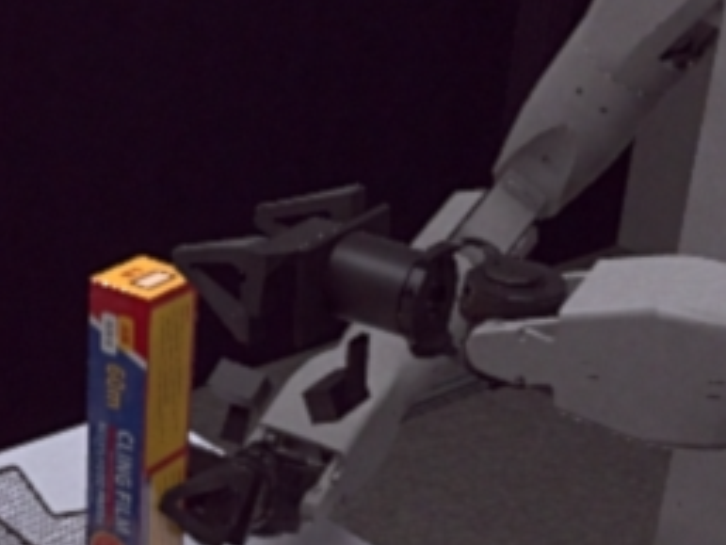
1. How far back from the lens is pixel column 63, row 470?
~1.46m
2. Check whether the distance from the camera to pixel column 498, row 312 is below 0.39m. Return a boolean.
false
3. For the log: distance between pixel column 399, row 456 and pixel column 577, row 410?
~2.03m
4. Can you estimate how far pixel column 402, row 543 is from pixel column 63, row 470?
~1.18m
